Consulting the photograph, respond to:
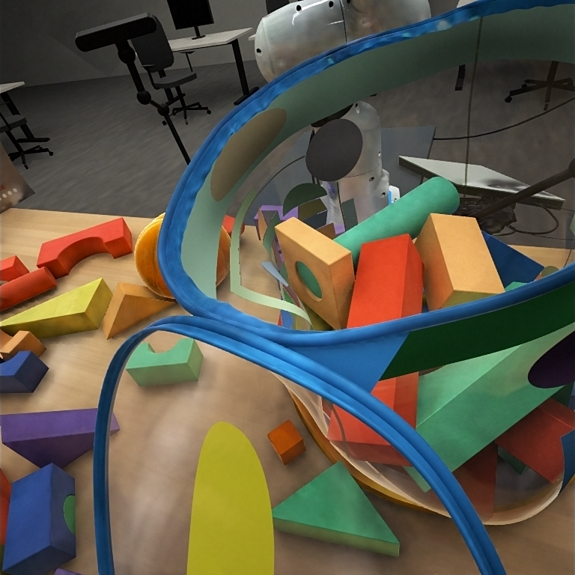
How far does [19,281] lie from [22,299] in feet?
0.100

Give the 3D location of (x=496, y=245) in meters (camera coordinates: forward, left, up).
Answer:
(0.299, -0.167, 0.033)

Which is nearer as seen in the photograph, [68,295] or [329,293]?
[329,293]

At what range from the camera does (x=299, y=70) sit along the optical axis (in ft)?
0.927

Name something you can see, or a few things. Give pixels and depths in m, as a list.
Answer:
- red cylinder block (27,291): 0.607 m
- red arch block (70,248): 0.664 m
- orange wedge block (129,298): 0.505 m

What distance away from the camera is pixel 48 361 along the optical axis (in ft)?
1.666

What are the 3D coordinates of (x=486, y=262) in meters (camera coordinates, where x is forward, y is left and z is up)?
(0.264, -0.140, 0.018)

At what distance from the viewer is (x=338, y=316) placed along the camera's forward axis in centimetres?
28.4

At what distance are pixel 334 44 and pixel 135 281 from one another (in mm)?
459

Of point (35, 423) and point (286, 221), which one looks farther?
point (35, 423)

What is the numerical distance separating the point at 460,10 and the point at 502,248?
0.601ft

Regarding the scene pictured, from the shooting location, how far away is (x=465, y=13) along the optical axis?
281 mm

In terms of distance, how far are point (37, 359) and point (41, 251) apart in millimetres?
262

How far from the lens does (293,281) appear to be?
0.331 metres

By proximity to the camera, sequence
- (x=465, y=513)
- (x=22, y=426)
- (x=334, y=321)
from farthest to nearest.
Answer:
1. (x=22, y=426)
2. (x=334, y=321)
3. (x=465, y=513)

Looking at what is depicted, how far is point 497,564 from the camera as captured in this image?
11.1 centimetres

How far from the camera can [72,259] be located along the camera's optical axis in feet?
2.207

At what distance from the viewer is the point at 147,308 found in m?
0.528
